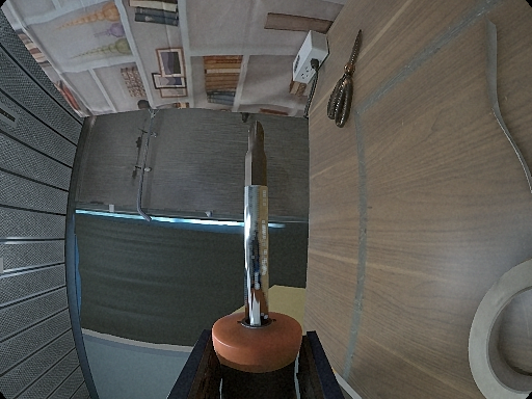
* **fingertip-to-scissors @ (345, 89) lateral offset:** right: 14.7 cm
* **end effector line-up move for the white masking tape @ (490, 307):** right: 16.6 cm; down: 1.4 cm
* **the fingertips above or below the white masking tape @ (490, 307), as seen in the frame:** below
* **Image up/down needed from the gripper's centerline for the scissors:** up
